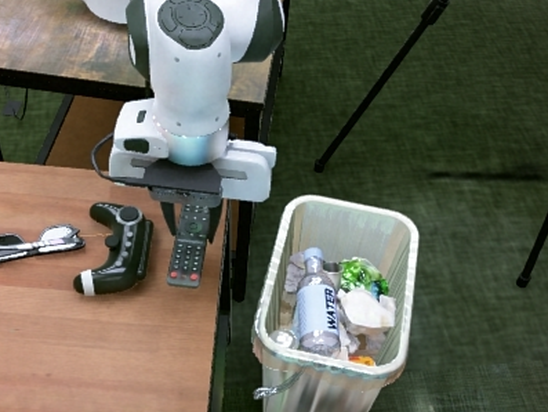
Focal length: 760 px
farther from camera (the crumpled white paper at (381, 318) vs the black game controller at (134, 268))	the crumpled white paper
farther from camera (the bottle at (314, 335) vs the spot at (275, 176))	the spot at (275, 176)
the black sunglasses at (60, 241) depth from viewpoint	1.08 meters
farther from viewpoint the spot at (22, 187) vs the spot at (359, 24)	the spot at (359, 24)
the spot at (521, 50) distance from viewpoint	2.32 meters
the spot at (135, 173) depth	0.94 meters
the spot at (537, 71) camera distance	2.26 meters
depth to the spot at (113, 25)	1.31 meters
